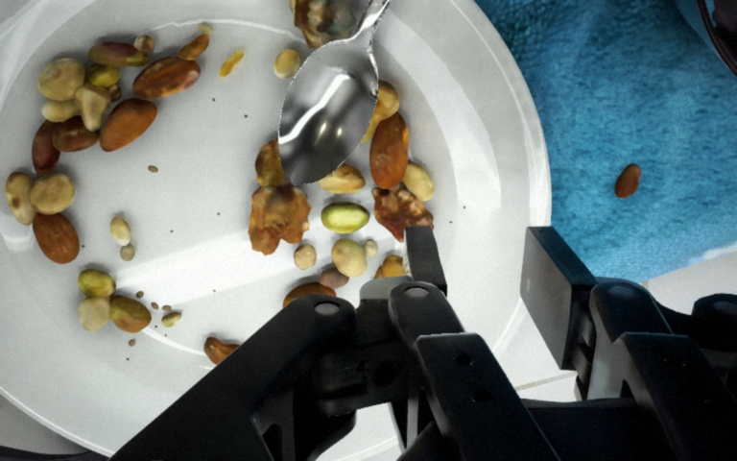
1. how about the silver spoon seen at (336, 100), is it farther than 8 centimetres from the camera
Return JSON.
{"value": true}
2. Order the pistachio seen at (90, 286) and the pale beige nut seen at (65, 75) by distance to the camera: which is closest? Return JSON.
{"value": "pale beige nut"}
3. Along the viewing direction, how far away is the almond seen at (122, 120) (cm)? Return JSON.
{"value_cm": 19.6}
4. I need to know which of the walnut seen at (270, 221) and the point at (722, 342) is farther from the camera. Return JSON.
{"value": "walnut seen at (270, 221)"}
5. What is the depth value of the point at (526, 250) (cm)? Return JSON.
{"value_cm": 16.7}
